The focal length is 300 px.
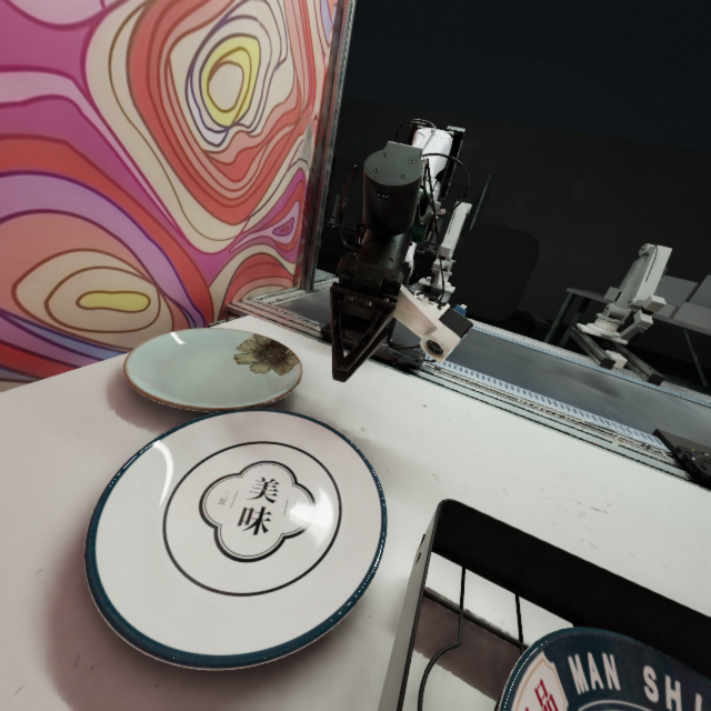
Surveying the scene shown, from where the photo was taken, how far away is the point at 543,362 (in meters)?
0.781

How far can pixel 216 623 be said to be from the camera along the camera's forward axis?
6.45 inches

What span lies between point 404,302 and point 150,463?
0.268m

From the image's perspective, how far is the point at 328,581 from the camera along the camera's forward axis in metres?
0.195

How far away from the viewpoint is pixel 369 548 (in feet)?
0.696

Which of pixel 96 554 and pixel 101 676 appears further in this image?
pixel 96 554

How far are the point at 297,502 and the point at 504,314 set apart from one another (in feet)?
6.663

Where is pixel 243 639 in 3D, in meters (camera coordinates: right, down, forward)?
(-0.057, 0.146, 0.156)

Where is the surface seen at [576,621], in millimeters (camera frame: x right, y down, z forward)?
(141, 171, 195)

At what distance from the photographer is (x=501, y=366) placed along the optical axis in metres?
0.685

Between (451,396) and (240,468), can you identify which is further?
(451,396)

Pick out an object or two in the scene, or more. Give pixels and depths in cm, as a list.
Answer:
- pale green plate [218, 364]: 39.7 cm
- white plate [253, 514]: 23.0 cm
- black dish rack [688, 634]: 17.4 cm

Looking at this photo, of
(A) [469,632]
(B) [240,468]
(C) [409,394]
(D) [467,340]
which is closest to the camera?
(A) [469,632]

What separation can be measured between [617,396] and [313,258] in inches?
31.37

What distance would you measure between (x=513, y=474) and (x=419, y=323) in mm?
208

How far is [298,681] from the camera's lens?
16.1cm

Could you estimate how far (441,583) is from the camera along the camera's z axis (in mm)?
223

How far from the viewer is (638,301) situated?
35.37 inches
